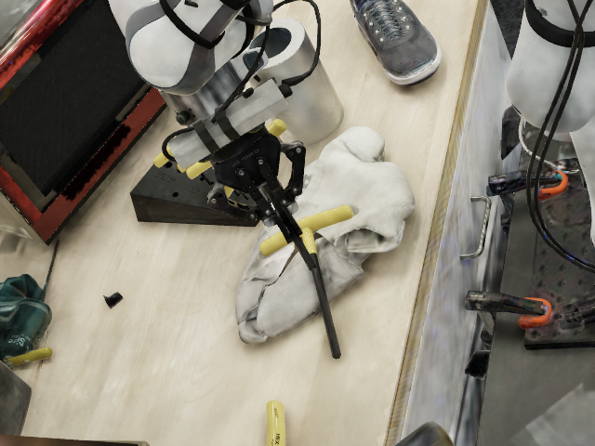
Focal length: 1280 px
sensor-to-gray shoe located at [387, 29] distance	5.9 ft
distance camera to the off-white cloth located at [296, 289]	5.2 ft
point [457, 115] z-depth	5.7 ft
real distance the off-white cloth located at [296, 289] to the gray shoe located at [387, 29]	1.4 ft
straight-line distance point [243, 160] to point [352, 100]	1.4 ft
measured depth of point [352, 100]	6.0 ft
